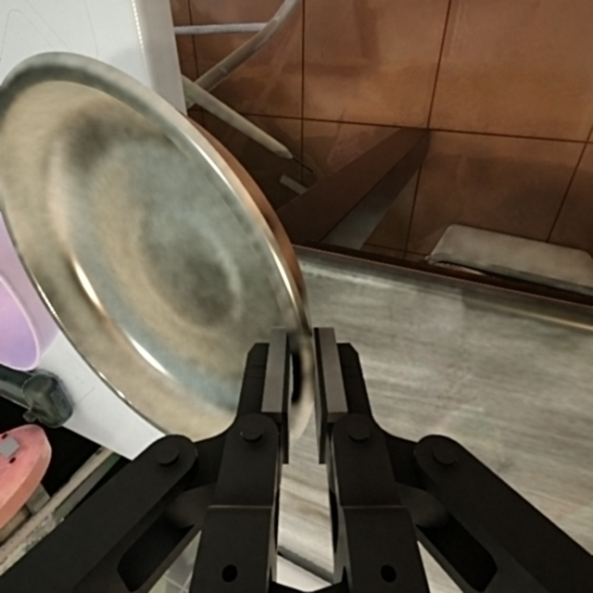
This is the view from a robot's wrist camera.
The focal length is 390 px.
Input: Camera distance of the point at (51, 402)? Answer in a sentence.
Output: The camera depth at the point at (51, 402) is 47.9 centimeters.
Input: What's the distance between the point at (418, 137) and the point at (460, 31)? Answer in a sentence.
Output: Measured in 3D, the distance from the point at (418, 137) to the point at (460, 31) is 21.1 centimeters.
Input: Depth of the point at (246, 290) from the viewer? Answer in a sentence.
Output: The camera is separated from the point at (246, 290) by 15.6 centimeters.
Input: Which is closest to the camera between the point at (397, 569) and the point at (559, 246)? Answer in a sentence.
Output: The point at (397, 569) and the point at (559, 246) differ in depth, and the closer of them is the point at (397, 569).
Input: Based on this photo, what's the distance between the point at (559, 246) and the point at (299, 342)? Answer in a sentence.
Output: distance from the point at (559, 246) to the point at (299, 342) is roughly 93.4 centimeters
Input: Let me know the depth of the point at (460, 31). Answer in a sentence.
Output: In camera coordinates, the point at (460, 31) has a depth of 74.1 centimeters.
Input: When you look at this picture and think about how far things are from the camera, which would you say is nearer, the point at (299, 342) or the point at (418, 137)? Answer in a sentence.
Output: The nearer to the camera, of the point at (299, 342) and the point at (418, 137), is the point at (299, 342).
